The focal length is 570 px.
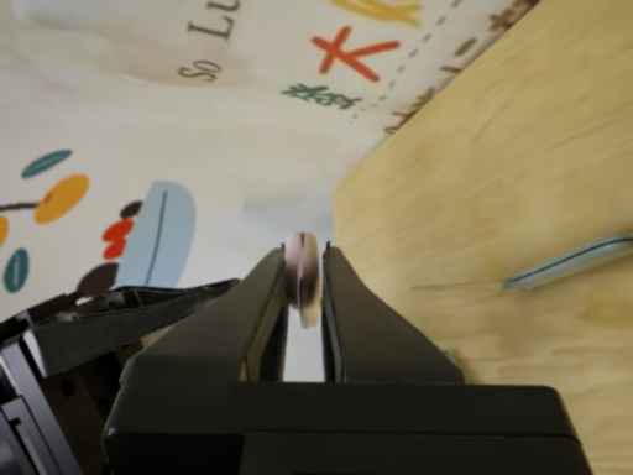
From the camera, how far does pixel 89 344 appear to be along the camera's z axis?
0.683 ft

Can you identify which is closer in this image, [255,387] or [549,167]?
[255,387]

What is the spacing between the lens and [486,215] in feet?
1.273

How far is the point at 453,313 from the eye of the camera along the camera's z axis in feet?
1.400

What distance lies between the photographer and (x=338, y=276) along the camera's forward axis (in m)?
0.133

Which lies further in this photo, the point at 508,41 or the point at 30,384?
the point at 508,41

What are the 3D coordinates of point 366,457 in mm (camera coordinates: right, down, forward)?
(7, 29, 75)

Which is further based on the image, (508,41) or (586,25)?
(508,41)

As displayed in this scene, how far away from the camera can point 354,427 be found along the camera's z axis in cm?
7.9

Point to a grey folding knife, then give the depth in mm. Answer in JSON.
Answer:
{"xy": [617, 246], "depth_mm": 266}

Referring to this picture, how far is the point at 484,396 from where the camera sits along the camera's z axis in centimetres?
8.3

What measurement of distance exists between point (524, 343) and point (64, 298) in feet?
0.864

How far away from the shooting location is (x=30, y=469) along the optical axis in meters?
0.217

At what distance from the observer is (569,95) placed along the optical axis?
0.317 m

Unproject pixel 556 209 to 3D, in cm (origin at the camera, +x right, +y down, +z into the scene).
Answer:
(13.8, -1.6, 32.6)

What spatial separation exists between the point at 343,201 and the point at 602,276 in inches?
14.13

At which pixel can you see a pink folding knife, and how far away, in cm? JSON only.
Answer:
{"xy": [307, 292], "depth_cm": 14.9}

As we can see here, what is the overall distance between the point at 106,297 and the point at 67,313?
0.030 metres

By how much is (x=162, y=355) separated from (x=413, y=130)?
1.370 ft
